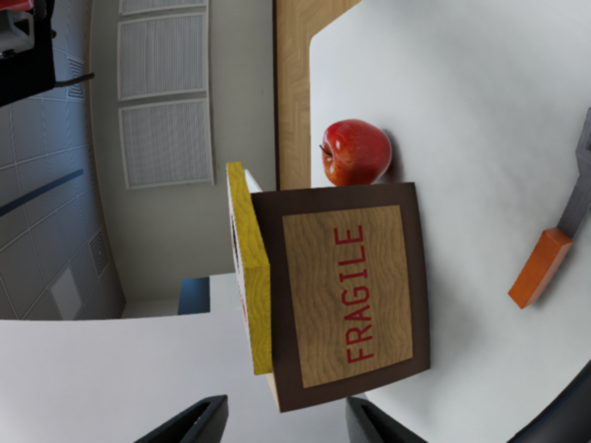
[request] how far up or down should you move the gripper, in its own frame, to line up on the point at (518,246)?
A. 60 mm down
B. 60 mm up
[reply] B
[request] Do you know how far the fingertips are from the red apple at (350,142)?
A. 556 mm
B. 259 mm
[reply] B
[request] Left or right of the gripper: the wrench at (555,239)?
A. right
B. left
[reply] A
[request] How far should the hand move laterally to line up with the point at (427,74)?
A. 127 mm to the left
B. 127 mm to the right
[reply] B
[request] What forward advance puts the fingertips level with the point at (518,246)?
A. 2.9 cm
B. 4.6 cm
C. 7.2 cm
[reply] C
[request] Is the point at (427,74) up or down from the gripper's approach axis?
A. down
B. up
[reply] B
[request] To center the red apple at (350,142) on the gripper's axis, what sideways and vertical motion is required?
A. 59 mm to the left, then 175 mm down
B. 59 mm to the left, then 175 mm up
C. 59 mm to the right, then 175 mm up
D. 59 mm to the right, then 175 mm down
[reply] C
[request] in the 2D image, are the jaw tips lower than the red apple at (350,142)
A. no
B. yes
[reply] B
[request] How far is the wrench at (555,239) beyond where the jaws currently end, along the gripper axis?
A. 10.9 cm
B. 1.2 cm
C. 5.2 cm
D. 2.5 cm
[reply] D
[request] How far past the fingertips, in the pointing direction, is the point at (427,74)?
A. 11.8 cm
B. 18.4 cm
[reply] A
